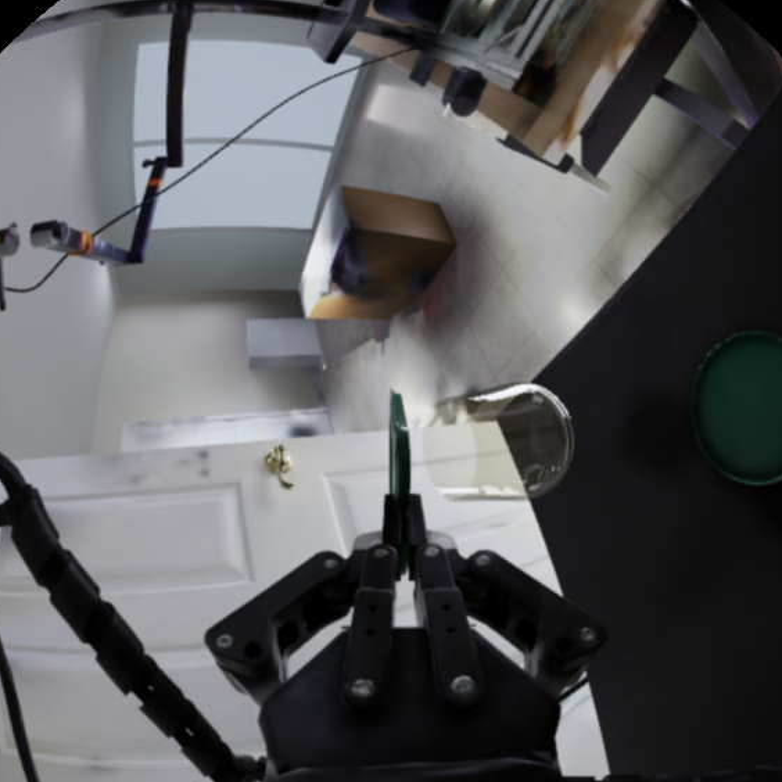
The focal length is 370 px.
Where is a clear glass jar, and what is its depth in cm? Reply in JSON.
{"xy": [509, 454], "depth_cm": 22.5}
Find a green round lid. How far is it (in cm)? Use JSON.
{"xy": [757, 379], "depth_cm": 13.3}
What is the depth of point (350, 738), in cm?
6.9
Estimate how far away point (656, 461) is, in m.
0.204
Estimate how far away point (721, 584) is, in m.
0.152
